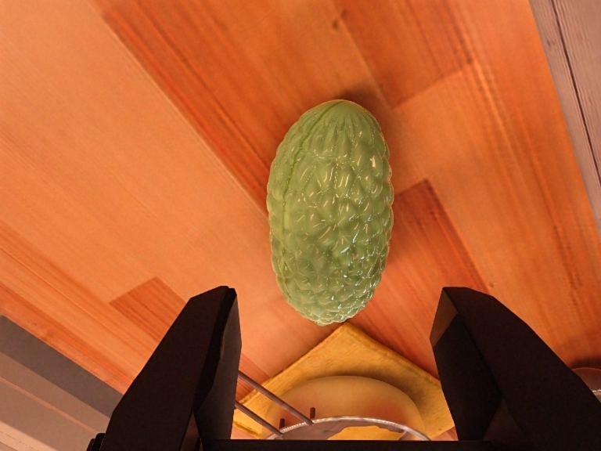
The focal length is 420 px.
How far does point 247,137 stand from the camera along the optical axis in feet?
0.479

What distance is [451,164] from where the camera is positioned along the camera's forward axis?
0.152m

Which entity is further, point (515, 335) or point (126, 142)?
point (126, 142)

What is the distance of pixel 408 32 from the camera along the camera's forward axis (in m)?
0.127

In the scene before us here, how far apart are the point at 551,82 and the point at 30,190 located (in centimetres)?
18.9

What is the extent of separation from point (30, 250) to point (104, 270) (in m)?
0.030

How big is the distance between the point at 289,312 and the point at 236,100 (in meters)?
0.101

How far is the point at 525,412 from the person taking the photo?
0.070 metres

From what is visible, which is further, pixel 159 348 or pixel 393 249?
pixel 393 249

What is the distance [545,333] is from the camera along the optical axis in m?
0.202

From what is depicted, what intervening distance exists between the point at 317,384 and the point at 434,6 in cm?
17.0

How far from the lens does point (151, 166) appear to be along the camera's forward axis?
15.2 cm

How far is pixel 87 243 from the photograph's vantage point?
0.566 ft

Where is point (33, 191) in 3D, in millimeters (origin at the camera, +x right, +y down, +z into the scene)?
(-102, -13, 158)

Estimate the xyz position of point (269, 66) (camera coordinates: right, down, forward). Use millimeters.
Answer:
(-10, -51, 132)

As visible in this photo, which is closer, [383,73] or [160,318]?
[383,73]

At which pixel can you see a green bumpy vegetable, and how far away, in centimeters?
[343, 149], 11.1 centimeters

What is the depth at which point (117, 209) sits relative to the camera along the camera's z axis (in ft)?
0.534

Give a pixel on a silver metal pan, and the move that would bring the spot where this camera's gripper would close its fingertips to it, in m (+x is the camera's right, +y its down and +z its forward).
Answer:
(365, 404), offset (0.020, 0.060, 0.085)
